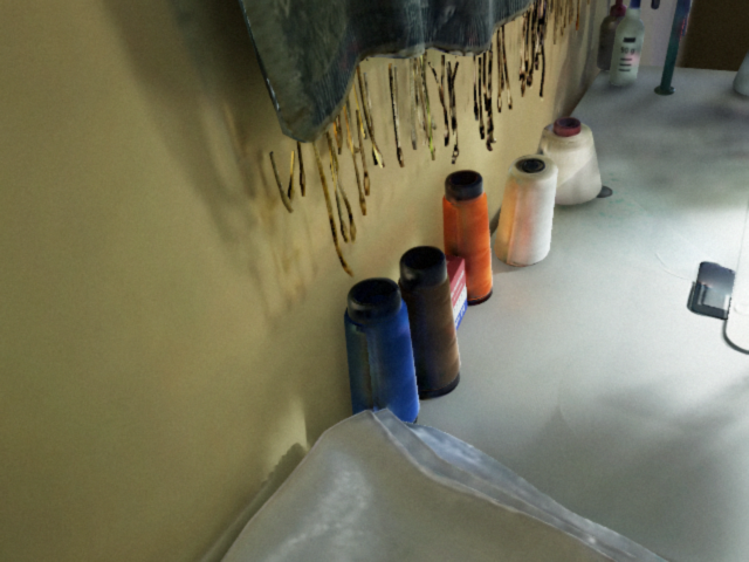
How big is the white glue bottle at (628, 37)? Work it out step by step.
Physical span: about 10.7 cm
Edges: (621, 86), (633, 9)
Span in the image = sqrt((633 - 621)^2 + (86 - 9)^2) = 78 px
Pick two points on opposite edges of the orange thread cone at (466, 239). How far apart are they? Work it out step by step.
Physical span: about 13.0 cm
Edges: (462, 169), (470, 305)
Span in the image = sqrt((470 - 462)^2 + (305 - 169)^2) = 136 px
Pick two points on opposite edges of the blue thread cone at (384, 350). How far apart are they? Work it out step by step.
Physical span: about 4.6 cm
Edges: (347, 354), (411, 348)
Span in the image = sqrt((411 - 347)^2 + (354 - 348)^2) = 64 px
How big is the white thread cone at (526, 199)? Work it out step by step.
Physical span: about 11.0 cm
Edges: (519, 266), (532, 154)
Span in the image = sqrt((532 - 519)^2 + (266 - 154)^2) = 113 px
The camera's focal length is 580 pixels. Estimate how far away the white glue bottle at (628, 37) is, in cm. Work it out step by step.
Distance = focal length * physical span / span in the image = 580 * 10.7 / 78 = 79.6 cm
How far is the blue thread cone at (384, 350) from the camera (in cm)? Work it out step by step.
Distance = focal length * physical span / span in the image = 580 * 4.6 / 64 = 41.7 cm
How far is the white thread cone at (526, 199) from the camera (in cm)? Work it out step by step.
Distance = focal length * physical span / span in the image = 580 * 11.0 / 113 = 56.5 cm
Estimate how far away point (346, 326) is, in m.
0.40
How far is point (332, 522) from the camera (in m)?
0.35
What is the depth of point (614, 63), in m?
0.87
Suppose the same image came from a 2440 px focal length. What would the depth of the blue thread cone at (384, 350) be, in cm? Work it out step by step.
Distance = focal length * physical span / span in the image = 2440 * 4.6 / 64 = 175.4 cm
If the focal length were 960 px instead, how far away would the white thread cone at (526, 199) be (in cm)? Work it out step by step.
Distance = focal length * physical span / span in the image = 960 * 11.0 / 113 = 93.5 cm
